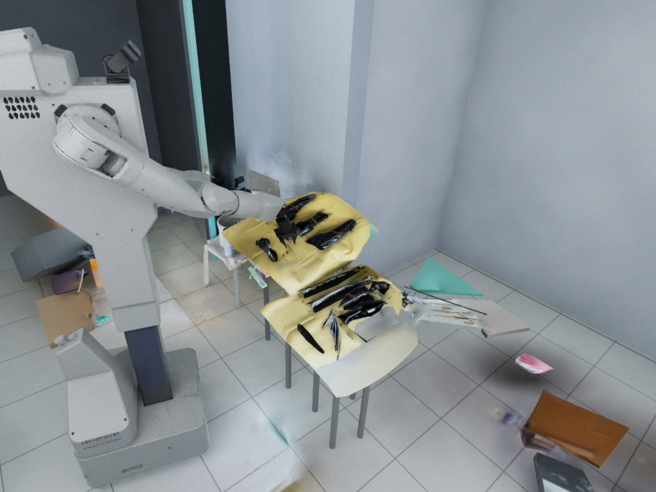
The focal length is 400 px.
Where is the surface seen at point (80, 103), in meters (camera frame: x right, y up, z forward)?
(-0.693, 0.399, 1.126)

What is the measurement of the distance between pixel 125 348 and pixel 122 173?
42.52 inches

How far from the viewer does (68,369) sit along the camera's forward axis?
1.572 metres

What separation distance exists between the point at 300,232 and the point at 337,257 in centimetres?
24.7

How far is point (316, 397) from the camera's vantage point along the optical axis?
2026 mm

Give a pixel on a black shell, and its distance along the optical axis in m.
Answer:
(368, 314), 1.579 m

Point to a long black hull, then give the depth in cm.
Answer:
(335, 279), 176.0 cm

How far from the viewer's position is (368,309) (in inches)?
63.01

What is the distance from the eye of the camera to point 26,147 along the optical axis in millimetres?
1129

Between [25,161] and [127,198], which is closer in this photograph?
[25,161]

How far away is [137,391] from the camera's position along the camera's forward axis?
1851 mm

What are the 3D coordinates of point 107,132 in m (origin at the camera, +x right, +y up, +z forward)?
(-0.594, 0.305, 1.086)

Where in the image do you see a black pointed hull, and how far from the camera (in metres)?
[357, 297], 1.644 metres

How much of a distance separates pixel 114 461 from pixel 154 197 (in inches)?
45.02

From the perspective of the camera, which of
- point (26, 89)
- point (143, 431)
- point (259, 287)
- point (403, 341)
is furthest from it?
point (259, 287)

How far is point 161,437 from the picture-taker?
165.4cm

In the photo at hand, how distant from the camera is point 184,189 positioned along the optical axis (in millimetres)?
1264

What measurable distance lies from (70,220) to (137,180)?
31.3 cm

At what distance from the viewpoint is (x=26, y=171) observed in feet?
3.798

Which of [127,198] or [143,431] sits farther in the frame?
[143,431]
